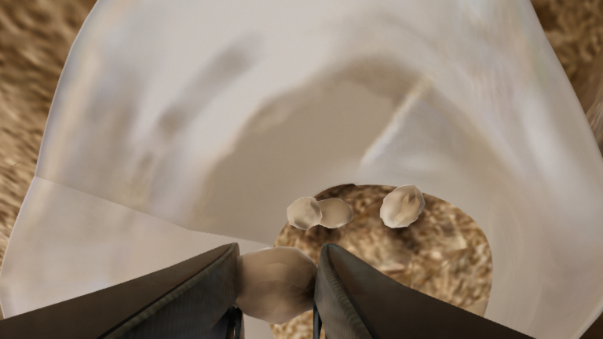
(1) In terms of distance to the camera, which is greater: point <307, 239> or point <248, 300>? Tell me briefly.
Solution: Between point <307, 239> and point <248, 300>, the greater distance from the camera belongs to point <307, 239>.
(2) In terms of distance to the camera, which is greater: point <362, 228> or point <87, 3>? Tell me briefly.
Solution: Between point <362, 228> and point <87, 3>, the greater distance from the camera belongs to point <362, 228>.
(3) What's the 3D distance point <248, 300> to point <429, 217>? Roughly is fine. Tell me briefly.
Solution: The distance of point <248, 300> from point <429, 217> is about 13 cm.
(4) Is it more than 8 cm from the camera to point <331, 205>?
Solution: Yes
